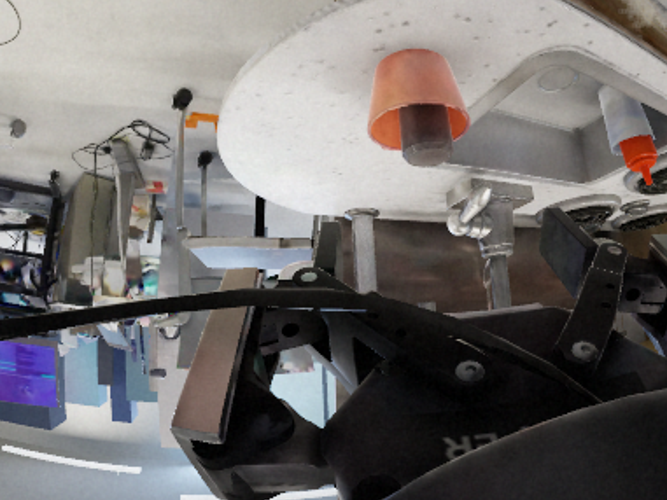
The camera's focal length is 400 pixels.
Query: Is the tap lever seen at (468, 226) set back farther from the camera than the red-capped squeeze bottle seen at (643, 147)?
Result: Yep.
Query: Given pixel (578, 207) and the orange container seen at (391, 91), return the one closer to the camera.
Result: Out of pixel (578, 207) and the orange container seen at (391, 91), closest to the camera is the orange container seen at (391, 91).
Query: When you look at this photo, can you tell me which of the two, pixel (401, 257) or pixel (123, 0), is positioned farther away from the camera that took it?
Result: Between pixel (401, 257) and pixel (123, 0), the greater distance from the camera belongs to pixel (123, 0).
Query: Is the distance from the camera to pixel (522, 312) smaller than the distance from the camera to pixel (258, 30)?
Result: Yep.
Query: Pixel (589, 312) is it farther from camera than pixel (133, 95)?
Result: Nope.
Query: In three-dimensional space, how far apart are the tap lever seen at (468, 226) and pixel (133, 95)? [cm]
Result: The actual distance between the tap lever seen at (468, 226) and pixel (133, 95) is close to 116.9 centimeters.
Query: How far is the red-capped squeeze bottle seen at (643, 147) to the orange container seen at (391, 91)? [cm]
Result: The distance from the red-capped squeeze bottle seen at (643, 147) to the orange container seen at (391, 91) is 26.4 centimeters.
